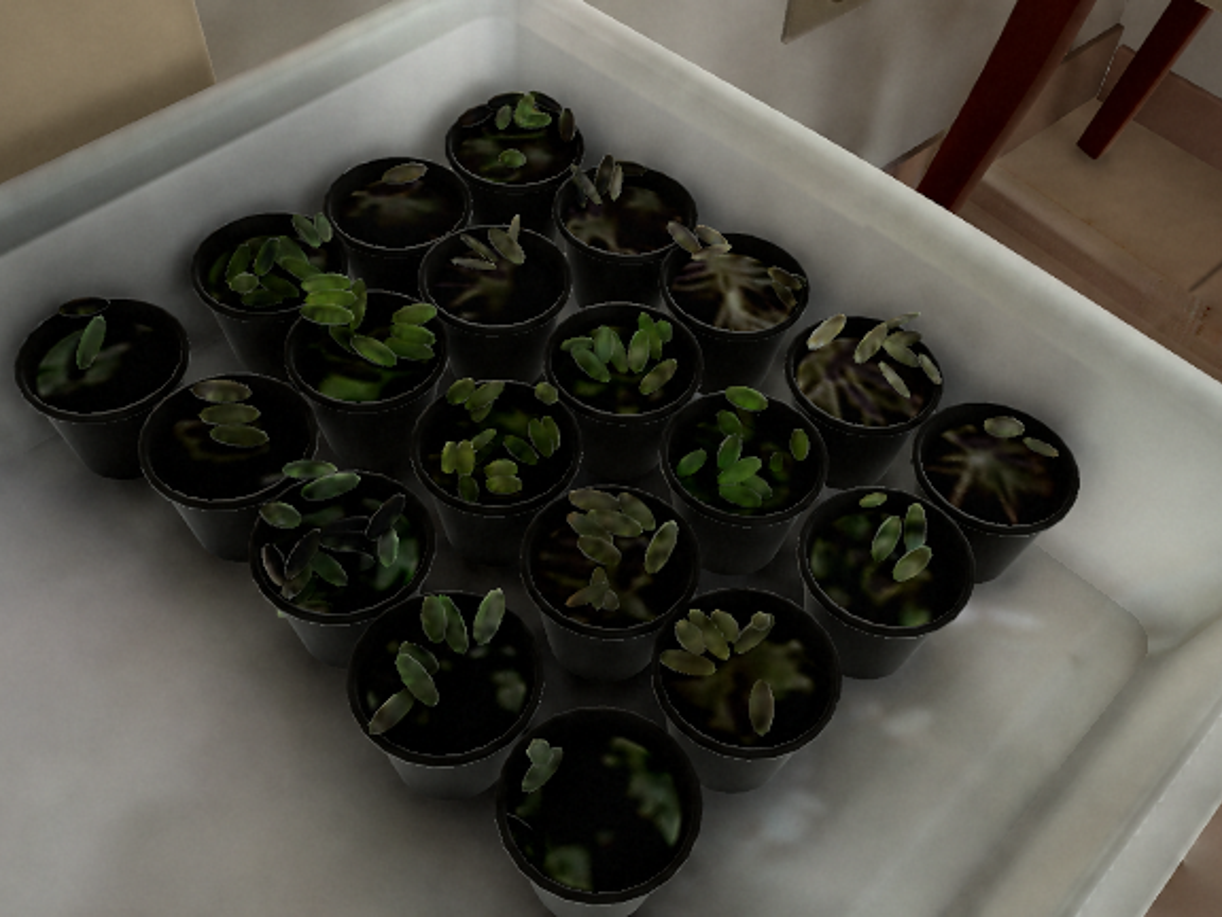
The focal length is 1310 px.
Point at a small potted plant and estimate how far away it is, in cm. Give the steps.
Pixel: (478, 491)
Endpoints: (443, 527), (539, 384)
Span in pixels = √((539 - 443)² + (527 - 384)²) = 172 px
Real span ≈ 5.9 cm
Depth = focal length · real span / span in pixels = 1310 · 5.9 / 172 = 44.9 cm
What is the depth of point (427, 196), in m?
0.520
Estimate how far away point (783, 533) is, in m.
0.446
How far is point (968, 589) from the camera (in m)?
0.412
